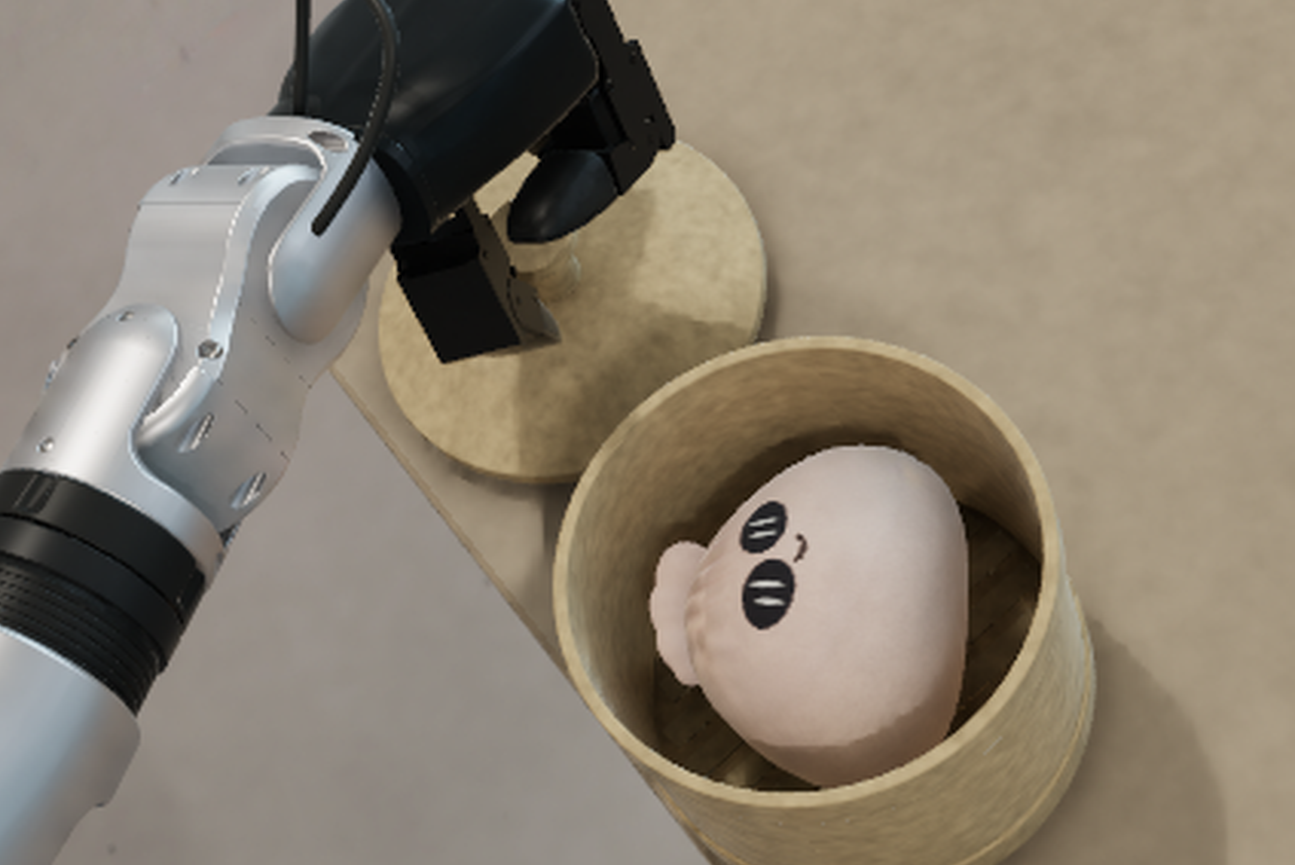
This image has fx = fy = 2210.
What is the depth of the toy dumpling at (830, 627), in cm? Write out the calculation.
True size ≈ 8.1 cm
Edges: (714, 705), (964, 539)
Size in the image = √((964 - 714)² + (705 - 539)²) = 300 px
Distance = focal length · true size / size in the image = 2210 · 8.1 / 300 = 59.7 cm
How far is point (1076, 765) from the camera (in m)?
0.613
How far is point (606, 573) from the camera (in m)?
0.625
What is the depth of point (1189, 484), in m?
0.641
